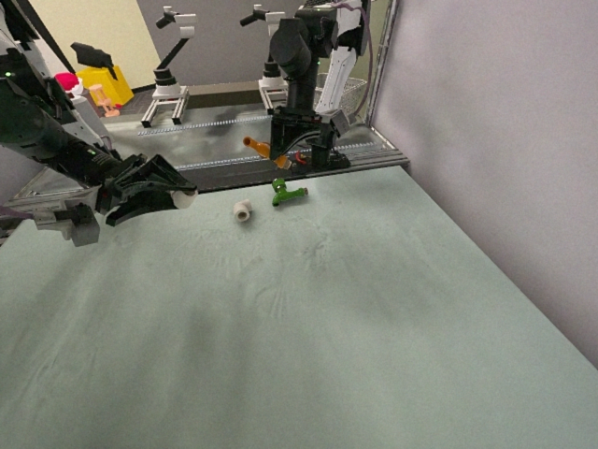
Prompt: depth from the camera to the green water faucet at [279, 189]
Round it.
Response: 24 in

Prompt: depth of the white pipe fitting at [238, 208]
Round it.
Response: 21 in

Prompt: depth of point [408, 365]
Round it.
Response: 14 in

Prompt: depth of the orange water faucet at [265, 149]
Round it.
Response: 18 in

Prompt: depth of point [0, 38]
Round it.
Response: 11 in

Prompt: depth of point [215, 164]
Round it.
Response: 29 in

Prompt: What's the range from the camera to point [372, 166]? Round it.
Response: 29 in

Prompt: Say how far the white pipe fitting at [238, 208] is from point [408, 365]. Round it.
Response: 19 in

